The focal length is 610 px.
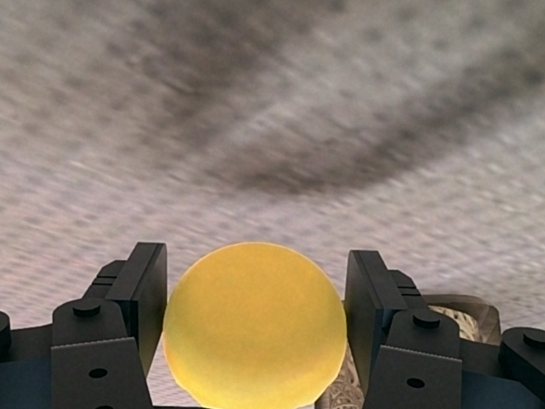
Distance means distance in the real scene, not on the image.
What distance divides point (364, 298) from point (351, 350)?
2.0 cm

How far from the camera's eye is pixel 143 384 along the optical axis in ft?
0.27

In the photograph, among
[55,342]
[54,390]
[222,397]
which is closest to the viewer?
[54,390]

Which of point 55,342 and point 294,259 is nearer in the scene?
point 55,342

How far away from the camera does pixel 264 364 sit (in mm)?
137

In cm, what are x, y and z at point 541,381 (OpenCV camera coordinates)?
(4.3, 2.8, 9.8)

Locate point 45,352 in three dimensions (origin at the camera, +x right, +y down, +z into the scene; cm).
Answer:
(-4.0, 2.6, 10.7)

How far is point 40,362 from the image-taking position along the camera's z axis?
0.10m

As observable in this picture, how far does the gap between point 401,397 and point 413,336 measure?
0.03m

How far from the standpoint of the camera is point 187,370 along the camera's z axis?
0.467 feet

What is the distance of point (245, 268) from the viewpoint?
0.15 m

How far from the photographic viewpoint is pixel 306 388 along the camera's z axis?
0.14m

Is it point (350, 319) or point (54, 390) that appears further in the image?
point (350, 319)

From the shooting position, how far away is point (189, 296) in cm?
14.8

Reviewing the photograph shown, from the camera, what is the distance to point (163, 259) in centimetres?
15.1

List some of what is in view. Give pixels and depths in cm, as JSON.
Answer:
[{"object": "yellow dome", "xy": [230, 308], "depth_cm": 14.5}]

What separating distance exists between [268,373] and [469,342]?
4.5 centimetres

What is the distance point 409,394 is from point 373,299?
0.143 ft
